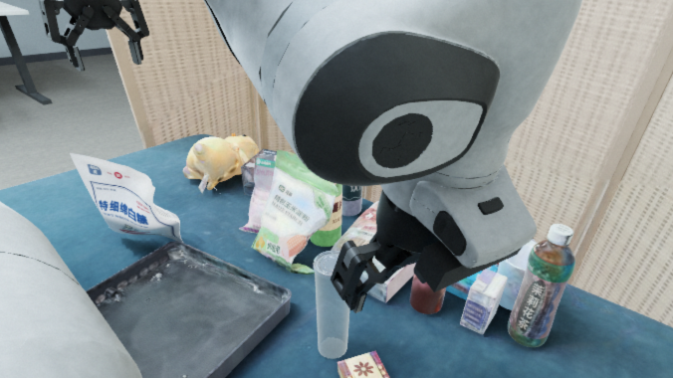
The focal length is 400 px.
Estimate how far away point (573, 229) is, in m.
1.255
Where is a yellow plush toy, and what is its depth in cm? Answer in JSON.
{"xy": [208, 162], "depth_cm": 93.3}
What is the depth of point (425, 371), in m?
0.584
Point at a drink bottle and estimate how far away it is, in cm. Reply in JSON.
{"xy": [548, 274], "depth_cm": 55.2}
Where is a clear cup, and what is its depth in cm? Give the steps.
Pixel: (335, 346)
Edge pixels: (316, 316), (349, 314)
Apparent size = sqrt((349 - 316)**2 + (316 - 314)**2) = 33 px
Real size ~ 4.5 cm
Distance = focal length * real size / apparent size = 400 * 4.5 / 33 = 54.5 cm
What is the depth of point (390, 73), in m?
0.169
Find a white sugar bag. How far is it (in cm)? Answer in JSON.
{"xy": [132, 210], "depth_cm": 68.6}
